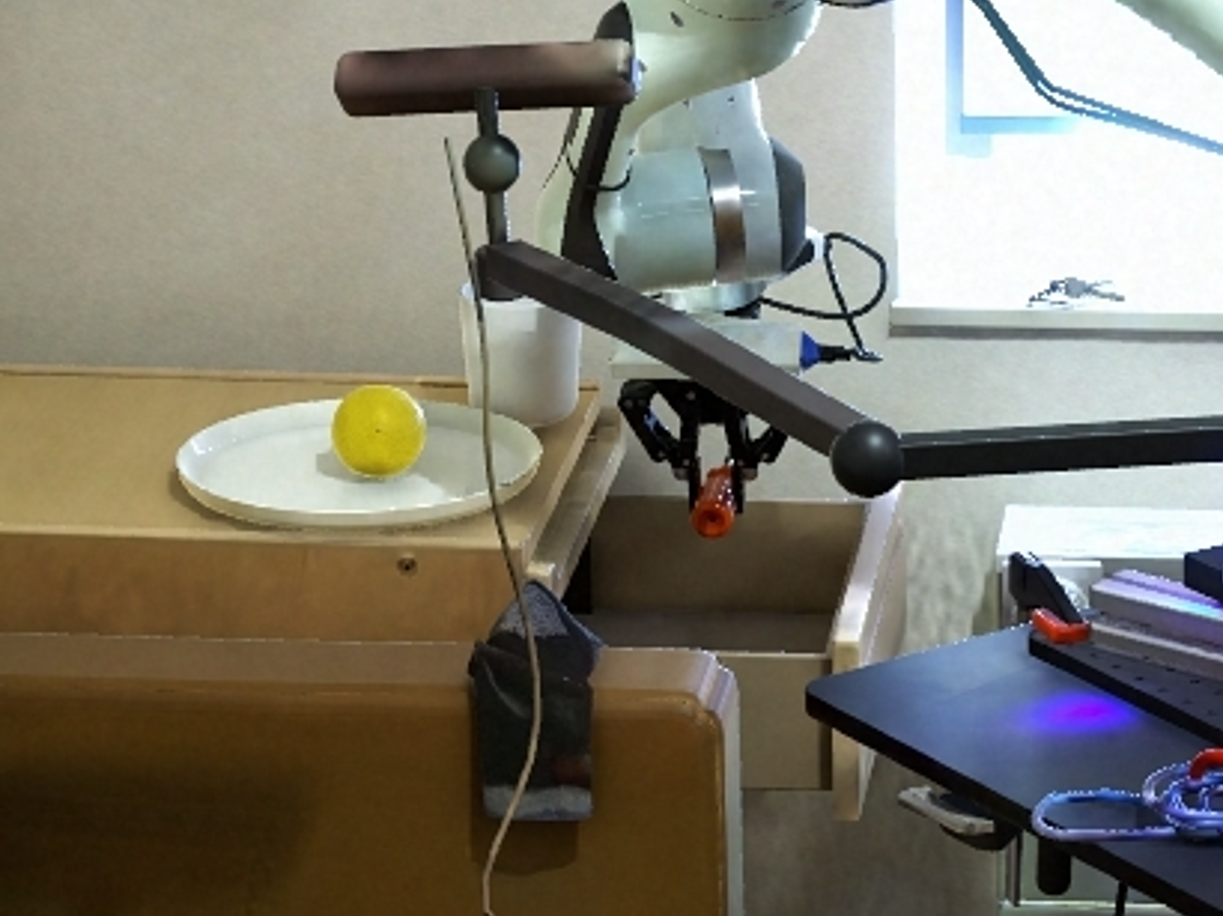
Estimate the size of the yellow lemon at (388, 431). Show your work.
True span ~ 6.8 cm
Edges: (331, 431), (426, 431)
Span in the image = 426 - 331 = 95 px
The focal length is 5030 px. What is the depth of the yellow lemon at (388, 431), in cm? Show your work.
Distance = focal length * true span / span in the image = 5030 * 6.8 / 95 = 360.0 cm
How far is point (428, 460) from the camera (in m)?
3.687
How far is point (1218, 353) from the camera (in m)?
3.947
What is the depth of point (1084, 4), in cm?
425.7
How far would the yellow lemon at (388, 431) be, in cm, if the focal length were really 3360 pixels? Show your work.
Distance = focal length * true span / span in the image = 3360 * 6.8 / 95 = 240.5 cm
